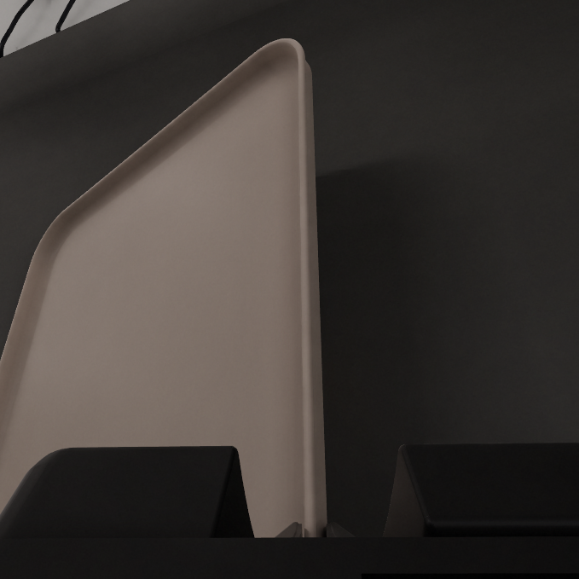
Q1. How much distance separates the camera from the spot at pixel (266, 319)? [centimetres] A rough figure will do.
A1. Around 21 cm.

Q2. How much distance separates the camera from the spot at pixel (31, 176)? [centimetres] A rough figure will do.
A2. Around 48 cm.

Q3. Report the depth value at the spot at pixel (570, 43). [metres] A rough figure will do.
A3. Around 0.32 m.

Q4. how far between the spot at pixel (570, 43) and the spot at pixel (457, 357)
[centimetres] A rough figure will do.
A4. Around 21 cm.

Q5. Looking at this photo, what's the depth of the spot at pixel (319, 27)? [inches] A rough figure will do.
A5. Around 17 in.

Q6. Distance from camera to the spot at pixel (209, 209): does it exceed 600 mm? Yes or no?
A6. No.

